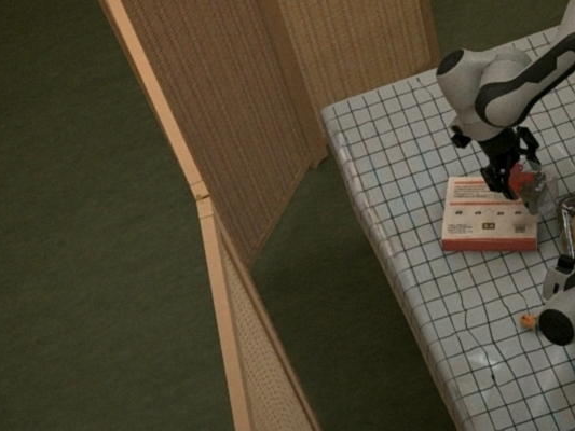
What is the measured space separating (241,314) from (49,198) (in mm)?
2449

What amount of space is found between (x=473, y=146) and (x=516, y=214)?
253 mm

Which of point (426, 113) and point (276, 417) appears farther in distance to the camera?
point (426, 113)

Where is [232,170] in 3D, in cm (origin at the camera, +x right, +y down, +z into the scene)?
(-14.9, -12.1, 346.1)

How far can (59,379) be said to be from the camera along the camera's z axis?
12.115 feet

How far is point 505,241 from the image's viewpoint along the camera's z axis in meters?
2.710

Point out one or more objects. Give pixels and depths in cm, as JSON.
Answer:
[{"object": "clear plastic container", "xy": [542, 186], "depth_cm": 260.1}]

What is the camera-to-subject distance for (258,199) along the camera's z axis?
3642 millimetres

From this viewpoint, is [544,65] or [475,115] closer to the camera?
[544,65]

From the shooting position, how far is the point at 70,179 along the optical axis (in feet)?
13.519

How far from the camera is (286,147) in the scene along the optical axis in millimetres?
3713

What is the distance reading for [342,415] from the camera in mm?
3426

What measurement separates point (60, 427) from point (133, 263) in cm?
55.3

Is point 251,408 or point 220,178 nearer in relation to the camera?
point 251,408

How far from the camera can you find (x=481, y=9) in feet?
13.579

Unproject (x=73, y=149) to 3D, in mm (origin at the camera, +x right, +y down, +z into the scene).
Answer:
(-700, -217, 4192)

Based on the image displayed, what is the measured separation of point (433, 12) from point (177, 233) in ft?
3.669

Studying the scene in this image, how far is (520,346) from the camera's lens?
2608 millimetres
